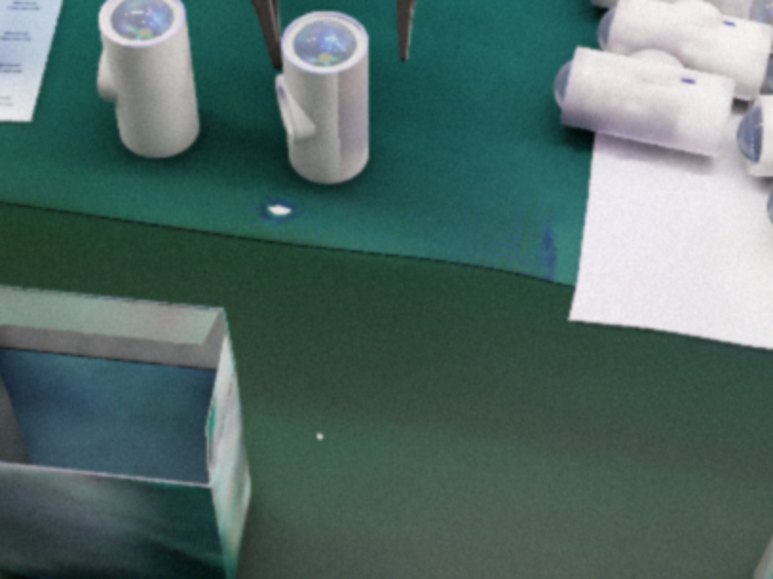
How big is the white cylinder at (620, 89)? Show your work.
True size ≈ 10.4 cm
Edges: (556, 75), (729, 113)
Size in the image = √((729 - 556)² + (113 - 75)²) = 177 px
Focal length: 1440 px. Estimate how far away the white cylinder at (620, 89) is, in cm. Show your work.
Distance from the camera = focal length × true size / size in the image = 1440 × 10.4 / 177 = 84.6 cm
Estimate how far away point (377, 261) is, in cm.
82.3
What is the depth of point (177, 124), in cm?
84.7
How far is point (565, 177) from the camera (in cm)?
86.4
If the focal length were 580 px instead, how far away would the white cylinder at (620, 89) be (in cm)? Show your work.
Distance from the camera = focal length × true size / size in the image = 580 × 10.4 / 177 = 34.1 cm
